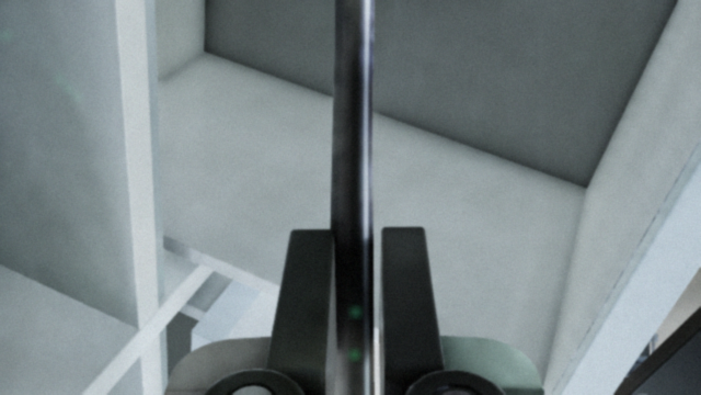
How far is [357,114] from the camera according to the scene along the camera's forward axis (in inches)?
3.93

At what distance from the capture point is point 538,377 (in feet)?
0.26

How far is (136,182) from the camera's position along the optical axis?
0.31 m

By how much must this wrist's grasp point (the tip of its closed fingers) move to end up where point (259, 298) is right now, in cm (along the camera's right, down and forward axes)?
(-6.1, 5.2, 32.5)

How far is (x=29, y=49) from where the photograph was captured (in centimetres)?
28.5

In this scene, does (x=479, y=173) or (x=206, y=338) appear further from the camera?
(x=479, y=173)

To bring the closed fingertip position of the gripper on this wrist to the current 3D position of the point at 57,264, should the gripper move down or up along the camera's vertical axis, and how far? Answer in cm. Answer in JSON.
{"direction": "down", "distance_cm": 2.3}

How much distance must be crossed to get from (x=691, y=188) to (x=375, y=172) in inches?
10.66

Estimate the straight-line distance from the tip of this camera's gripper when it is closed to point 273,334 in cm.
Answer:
3.3

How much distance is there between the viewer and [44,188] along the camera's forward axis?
33.5 cm

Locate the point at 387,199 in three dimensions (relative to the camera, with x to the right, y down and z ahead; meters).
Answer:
(0.025, 0.001, 0.461)

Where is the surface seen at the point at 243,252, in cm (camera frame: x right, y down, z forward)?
(-6.4, 3.3, 39.9)

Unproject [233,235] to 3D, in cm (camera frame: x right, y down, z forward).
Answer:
(-7.2, 2.3, 40.9)

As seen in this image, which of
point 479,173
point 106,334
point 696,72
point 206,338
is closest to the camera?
point 696,72

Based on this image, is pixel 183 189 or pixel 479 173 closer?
pixel 183 189

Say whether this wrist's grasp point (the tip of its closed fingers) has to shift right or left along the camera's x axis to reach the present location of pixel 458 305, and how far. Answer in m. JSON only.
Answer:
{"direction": "right", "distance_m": 0.063}

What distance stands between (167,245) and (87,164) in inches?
4.05

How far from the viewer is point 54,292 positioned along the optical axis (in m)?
0.38

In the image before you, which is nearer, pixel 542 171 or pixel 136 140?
pixel 136 140

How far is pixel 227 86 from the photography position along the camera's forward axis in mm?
543

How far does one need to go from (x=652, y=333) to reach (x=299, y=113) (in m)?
0.33

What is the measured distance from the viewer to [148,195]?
1.075 ft

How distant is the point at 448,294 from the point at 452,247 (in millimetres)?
43

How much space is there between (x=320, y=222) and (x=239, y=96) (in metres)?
0.16

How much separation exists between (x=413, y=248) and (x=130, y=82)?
0.696 feet

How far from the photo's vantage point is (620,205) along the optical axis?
0.34 meters

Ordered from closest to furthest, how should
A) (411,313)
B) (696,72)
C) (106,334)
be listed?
(411,313)
(696,72)
(106,334)
